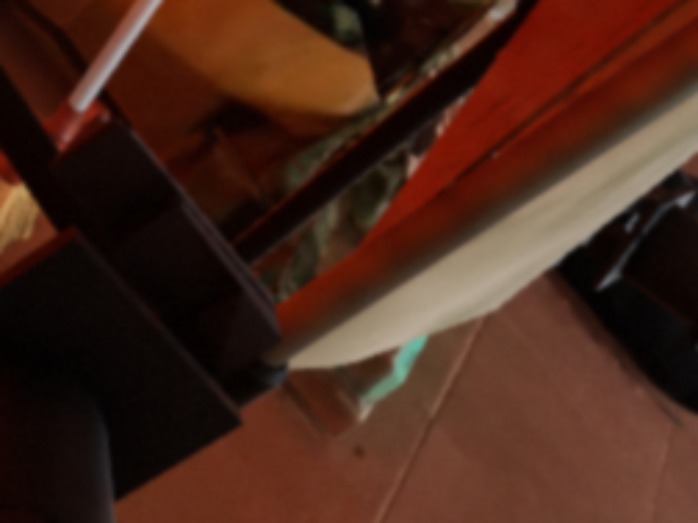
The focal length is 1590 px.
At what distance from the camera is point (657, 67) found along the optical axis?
16.23 inches

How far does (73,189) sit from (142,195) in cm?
1.6

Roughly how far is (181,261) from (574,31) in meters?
0.253

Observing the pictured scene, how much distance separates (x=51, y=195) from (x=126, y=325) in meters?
0.151

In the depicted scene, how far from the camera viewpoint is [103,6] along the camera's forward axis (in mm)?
1851

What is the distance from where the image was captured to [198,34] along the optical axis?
1813 mm

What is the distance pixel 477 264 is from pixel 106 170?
0.206 m

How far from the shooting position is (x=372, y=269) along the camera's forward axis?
460 mm

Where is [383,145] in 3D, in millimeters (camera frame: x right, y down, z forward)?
(23, -80, 1123)

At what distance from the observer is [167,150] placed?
6.125 ft

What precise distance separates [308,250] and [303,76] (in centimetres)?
19.3

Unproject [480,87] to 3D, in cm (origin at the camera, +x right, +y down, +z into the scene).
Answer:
(5.0, -6.8, 63.8)

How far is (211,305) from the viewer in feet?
1.234

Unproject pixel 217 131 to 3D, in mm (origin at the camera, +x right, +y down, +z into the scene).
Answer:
(-151, -150, 1838)

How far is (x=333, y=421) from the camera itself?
1.847 m

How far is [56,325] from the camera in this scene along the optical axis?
1.138 feet

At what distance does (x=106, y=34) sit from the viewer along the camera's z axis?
1.858 meters

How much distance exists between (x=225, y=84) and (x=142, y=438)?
4.831 feet
